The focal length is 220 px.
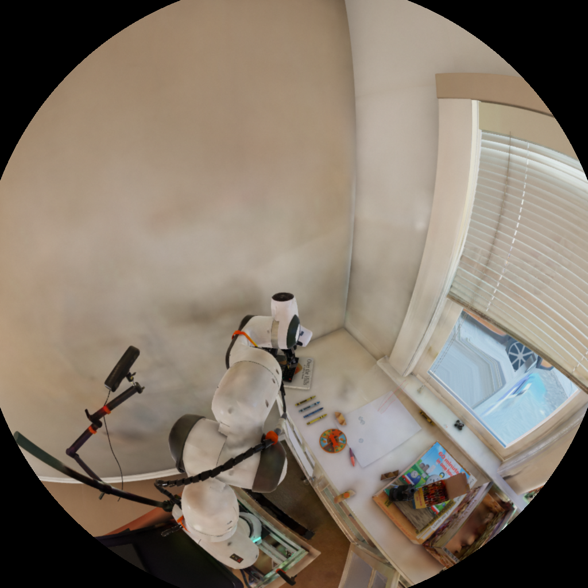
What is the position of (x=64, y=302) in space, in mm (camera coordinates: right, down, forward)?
(-747, 27, 422)

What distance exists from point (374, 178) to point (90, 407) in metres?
1.585

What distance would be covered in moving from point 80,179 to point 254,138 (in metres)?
0.512

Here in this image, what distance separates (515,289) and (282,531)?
1.097 meters

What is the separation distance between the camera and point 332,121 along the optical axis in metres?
0.558

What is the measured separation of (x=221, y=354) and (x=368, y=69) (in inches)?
47.83

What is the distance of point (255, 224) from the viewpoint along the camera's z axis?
642 mm

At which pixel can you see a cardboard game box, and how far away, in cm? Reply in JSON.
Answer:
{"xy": [393, 515], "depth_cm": 34.6}

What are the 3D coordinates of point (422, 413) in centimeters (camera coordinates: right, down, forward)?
(50.7, 47.3, 66.3)

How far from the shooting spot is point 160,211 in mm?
488

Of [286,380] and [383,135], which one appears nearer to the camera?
[383,135]

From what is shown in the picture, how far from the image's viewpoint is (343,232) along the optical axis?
81.5cm

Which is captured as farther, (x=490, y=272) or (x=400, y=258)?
(x=400, y=258)

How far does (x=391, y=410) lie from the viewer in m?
0.707

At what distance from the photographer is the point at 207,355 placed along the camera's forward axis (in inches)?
31.66

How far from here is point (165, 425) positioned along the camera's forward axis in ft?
2.949

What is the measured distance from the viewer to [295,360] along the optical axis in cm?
77.6

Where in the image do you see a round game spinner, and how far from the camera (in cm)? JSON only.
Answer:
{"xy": [331, 438], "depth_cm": 63.8}

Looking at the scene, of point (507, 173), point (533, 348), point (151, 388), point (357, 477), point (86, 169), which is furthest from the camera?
point (151, 388)
